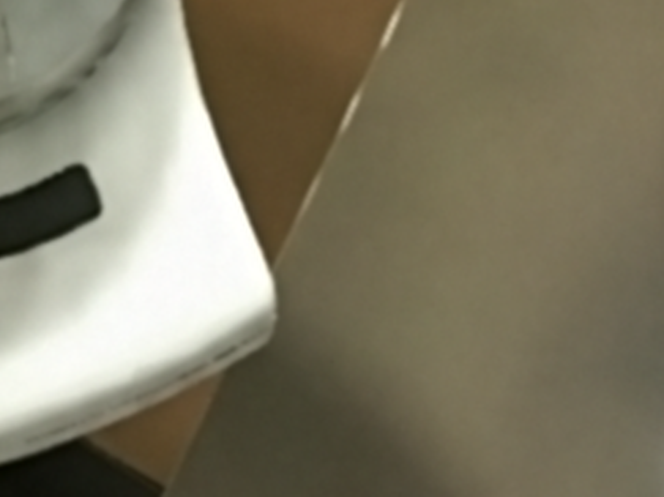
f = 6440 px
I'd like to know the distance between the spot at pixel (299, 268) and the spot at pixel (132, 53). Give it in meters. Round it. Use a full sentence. The estimated distance from the spot at pixel (132, 53) to the spot at pixel (299, 268) is 0.4 m.
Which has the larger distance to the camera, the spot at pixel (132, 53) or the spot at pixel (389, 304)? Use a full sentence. As for the spot at pixel (132, 53) and the spot at pixel (389, 304), the farther away is the spot at pixel (389, 304).
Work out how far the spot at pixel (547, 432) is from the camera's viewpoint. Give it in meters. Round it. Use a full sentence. In camera coordinates, the spot at pixel (547, 432) has a depth of 1.5 m.
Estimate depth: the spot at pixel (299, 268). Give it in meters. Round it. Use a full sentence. The camera is separated from the spot at pixel (299, 268) by 1.5 m.
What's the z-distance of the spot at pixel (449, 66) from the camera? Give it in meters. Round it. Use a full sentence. The spot at pixel (449, 66) has a depth from the camera of 1.5 m.
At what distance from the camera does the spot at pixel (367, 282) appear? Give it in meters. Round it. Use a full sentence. The camera is separated from the spot at pixel (367, 282) by 1.5 m.
